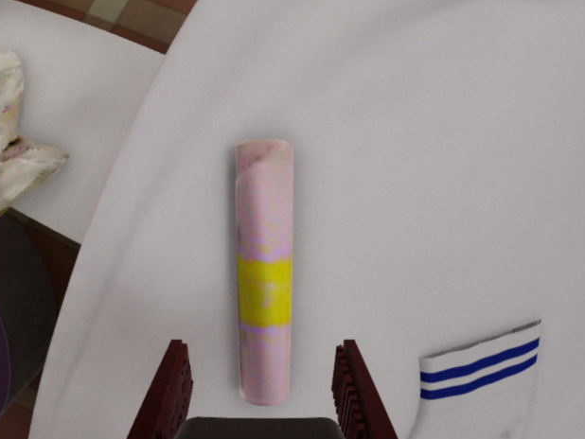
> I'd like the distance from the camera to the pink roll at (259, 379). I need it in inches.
8.3 in
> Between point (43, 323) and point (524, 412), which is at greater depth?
Point (43, 323)
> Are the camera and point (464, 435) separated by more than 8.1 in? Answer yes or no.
Yes
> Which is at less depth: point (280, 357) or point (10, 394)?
Point (280, 357)
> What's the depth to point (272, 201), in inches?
7.9 in
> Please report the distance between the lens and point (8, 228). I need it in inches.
30.1 in
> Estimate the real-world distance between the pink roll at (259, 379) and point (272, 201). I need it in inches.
4.0 in
